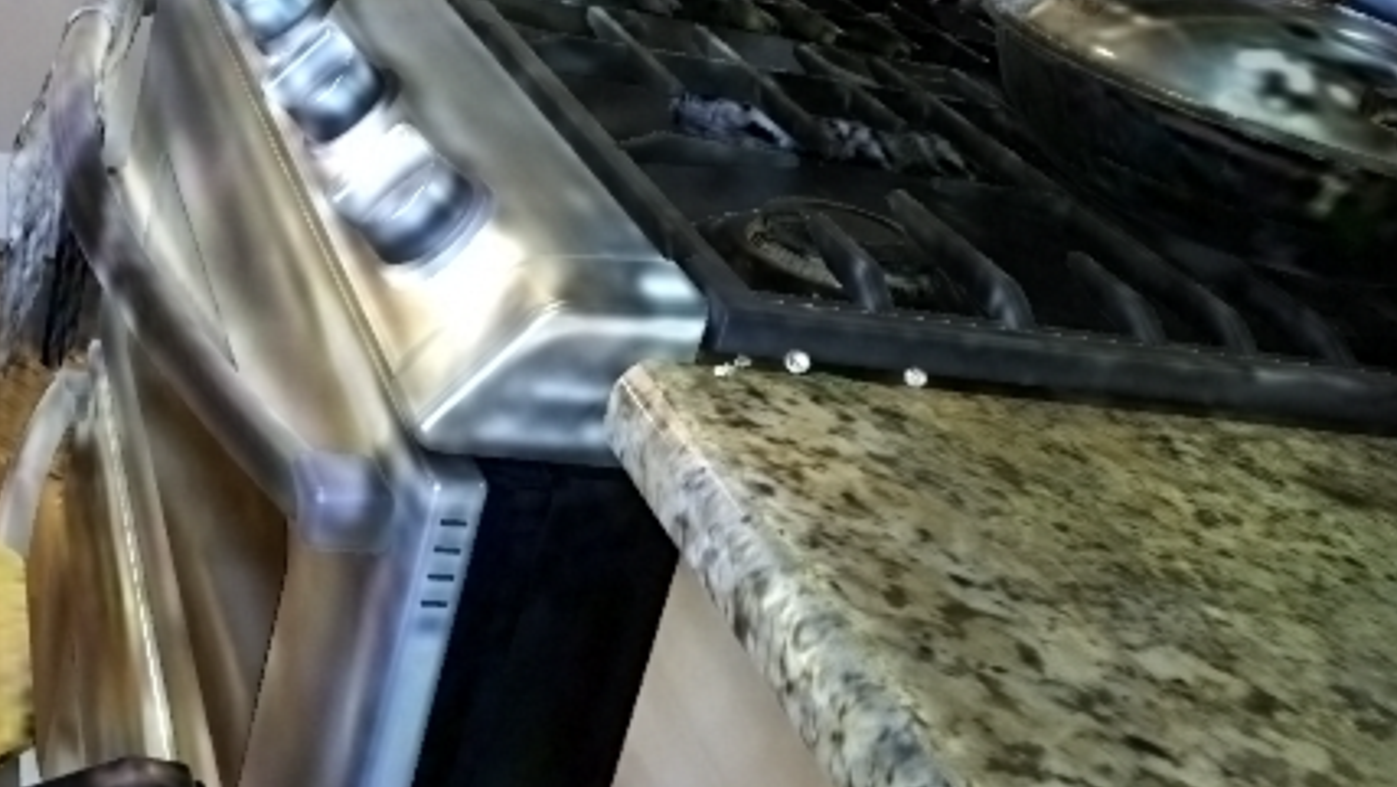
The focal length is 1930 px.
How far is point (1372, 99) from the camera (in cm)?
68.1
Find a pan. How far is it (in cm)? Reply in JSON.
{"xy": [1130, 148], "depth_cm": 78.2}
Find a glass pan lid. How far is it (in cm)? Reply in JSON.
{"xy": [1108, 14], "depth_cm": 81.3}
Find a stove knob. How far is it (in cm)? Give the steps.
Pixel: (409, 213)
Endpoints: (362, 156), (443, 238)
Size in pixels = √((443 − 362)² + (238 − 156)²) = 115 px
Physical size ≈ 4.0 cm
Distance = focal length × physical size ÷ size in pixels = 1930 × 4.0 ÷ 115 = 67.1 cm
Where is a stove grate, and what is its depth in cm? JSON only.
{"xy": [739, 308], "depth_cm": 62.7}
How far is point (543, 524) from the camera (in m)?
0.630
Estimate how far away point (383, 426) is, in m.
0.665
